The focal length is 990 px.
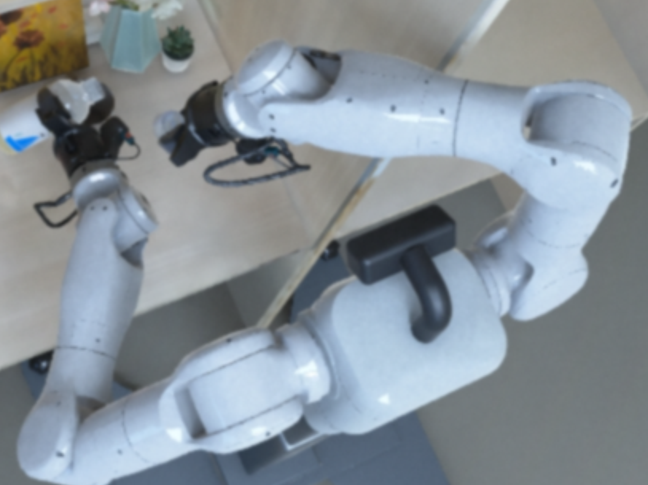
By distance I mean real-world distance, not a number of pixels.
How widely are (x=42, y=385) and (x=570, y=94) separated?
1633 mm

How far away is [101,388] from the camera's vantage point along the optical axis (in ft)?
4.319

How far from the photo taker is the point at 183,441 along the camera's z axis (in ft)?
3.801

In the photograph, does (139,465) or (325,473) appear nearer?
(139,465)

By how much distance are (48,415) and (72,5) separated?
717mm

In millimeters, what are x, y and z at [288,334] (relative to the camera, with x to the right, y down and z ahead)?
(-40, 107, 1150)

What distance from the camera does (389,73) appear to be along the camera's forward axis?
40.63 inches

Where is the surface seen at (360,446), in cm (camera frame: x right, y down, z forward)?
(8.8, 48.9, 239.5)

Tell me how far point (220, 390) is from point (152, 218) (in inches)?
14.66

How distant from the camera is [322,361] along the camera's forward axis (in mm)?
1139

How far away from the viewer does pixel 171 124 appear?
4.166 ft

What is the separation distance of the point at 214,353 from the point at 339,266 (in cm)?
143.3

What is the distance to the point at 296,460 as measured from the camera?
2275 millimetres

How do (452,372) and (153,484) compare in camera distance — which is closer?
(452,372)

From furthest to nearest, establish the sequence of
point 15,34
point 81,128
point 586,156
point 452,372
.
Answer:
point 15,34 > point 81,128 > point 452,372 > point 586,156

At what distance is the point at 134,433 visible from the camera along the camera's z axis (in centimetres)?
117.6

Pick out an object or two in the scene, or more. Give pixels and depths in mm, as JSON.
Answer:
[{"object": "light blue vase", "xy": [129, 29], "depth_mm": 1658}, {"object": "small potted succulent", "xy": [182, 51], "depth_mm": 1760}]

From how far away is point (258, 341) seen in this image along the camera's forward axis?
1.121 metres
